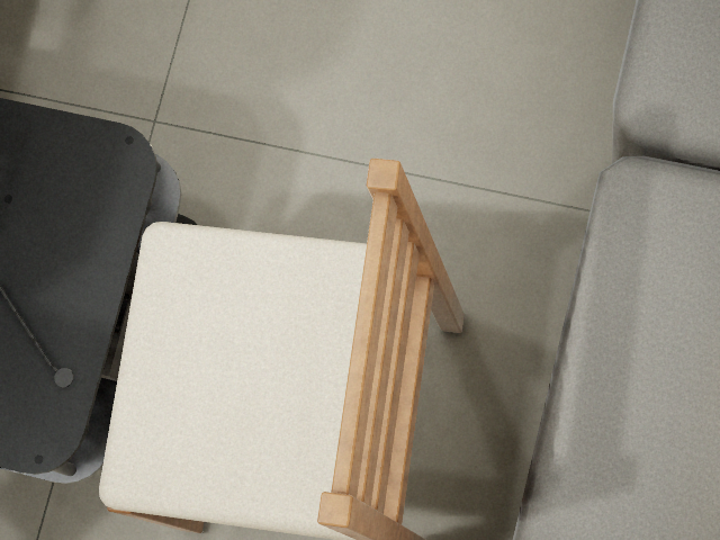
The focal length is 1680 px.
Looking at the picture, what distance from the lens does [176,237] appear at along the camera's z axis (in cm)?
236.1

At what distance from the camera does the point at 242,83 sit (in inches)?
114.45

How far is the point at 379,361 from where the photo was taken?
198.5 centimetres

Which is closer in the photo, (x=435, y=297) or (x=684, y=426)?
(x=684, y=426)

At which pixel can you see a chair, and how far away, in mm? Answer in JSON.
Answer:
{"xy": [293, 424], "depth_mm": 2279}

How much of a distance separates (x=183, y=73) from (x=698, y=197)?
1021 millimetres

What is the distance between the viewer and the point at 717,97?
7.648 ft

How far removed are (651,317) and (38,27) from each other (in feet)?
4.26

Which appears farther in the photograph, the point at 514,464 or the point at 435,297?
the point at 514,464

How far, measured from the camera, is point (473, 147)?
282.4 centimetres

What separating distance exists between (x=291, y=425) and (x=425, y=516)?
1.647 ft

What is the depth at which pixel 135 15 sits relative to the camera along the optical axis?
296.4 centimetres

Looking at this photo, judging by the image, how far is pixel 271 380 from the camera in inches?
90.43

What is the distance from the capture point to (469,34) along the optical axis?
9.410 ft

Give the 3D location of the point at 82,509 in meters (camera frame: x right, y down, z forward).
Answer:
(-0.461, 0.397, 2.784)

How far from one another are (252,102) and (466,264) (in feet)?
1.55

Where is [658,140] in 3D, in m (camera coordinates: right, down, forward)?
(0.419, -0.182, 2.352)

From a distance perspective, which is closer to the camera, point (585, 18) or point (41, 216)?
point (41, 216)
